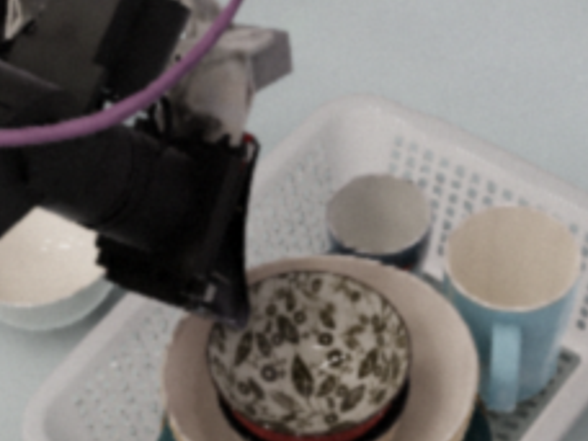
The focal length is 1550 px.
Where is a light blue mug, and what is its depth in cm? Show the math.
Position in the image: (517, 272)
Endpoints: (513, 203), (513, 409)
Size in the image = 409 - 203 = 206 px
Physical size ≈ 12.8 cm
Depth = focal length * physical size / size in the image = 1550 * 12.8 / 206 = 96.3 cm
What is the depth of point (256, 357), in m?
0.94
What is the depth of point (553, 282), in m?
0.99
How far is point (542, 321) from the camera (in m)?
0.93
